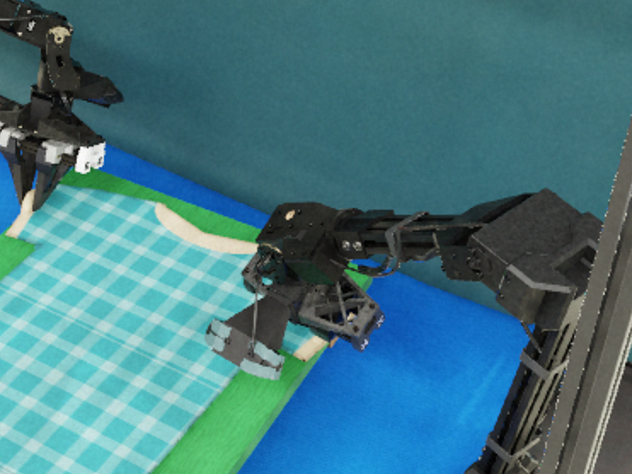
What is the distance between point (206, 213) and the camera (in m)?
1.55

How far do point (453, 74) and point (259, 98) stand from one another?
28.6 cm

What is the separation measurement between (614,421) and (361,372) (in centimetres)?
28.8

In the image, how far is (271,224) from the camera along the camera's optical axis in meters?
1.20

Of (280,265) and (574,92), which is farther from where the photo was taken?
(574,92)

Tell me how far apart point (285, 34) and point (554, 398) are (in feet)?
1.74

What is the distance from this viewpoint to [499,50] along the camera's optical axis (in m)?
1.38

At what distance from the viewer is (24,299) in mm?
1415

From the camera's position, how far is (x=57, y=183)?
60.10 inches

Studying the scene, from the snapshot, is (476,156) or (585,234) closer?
(585,234)

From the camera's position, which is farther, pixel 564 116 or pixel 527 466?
pixel 564 116

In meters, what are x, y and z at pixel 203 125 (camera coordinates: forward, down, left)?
(1.682, -0.148, 0.149)

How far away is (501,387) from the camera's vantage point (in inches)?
57.89

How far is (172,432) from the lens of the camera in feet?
4.20

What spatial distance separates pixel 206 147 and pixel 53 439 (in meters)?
0.55

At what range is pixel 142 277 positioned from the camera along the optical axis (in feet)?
4.76

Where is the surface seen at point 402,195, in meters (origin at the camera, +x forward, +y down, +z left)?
(1.565, -0.051, -0.106)
